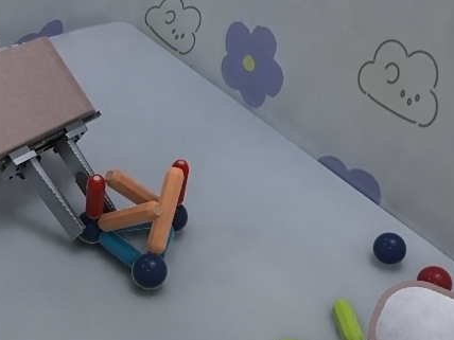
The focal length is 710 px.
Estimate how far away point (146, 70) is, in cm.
101.4
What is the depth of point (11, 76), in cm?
70.5
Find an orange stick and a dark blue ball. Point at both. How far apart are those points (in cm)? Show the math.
Orange stick: at (146, 210), depth ≈ 64.1 cm
Dark blue ball: at (143, 269), depth ≈ 65.7 cm
Gap in the image plane ≈ 5.6 cm
Depth gap = 65.7 - 64.1 = 1.6 cm
Straight-line distance = √(gap in the image plane² + depth gap²) = √(5.6² + 1.6²) = 5.8 cm
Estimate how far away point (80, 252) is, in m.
0.71
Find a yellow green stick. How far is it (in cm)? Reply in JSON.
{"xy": [350, 328], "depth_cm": 64.4}
